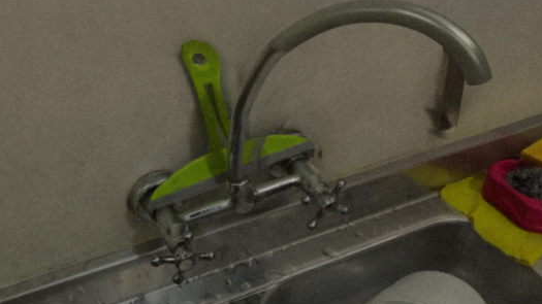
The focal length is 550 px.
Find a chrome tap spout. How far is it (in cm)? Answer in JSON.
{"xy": [418, 22], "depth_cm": 36.0}
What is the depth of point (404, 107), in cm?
69.2
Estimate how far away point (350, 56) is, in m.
0.619
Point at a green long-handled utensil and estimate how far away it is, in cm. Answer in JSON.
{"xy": [196, 176], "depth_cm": 58.6}
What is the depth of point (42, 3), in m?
0.468
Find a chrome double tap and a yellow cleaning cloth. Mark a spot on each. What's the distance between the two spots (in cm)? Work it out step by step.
Chrome double tap: pixel (171, 213), depth ≈ 57.3 cm
Yellow cleaning cloth: pixel (505, 238), depth ≈ 68.3 cm
Offset across the image ≈ 40.0 cm
Depth offset = 68.3 - 57.3 = 11.0 cm
Total distance = √(offset across the image² + depth offset²) = √(40.0² + 11.0²) = 41.5 cm
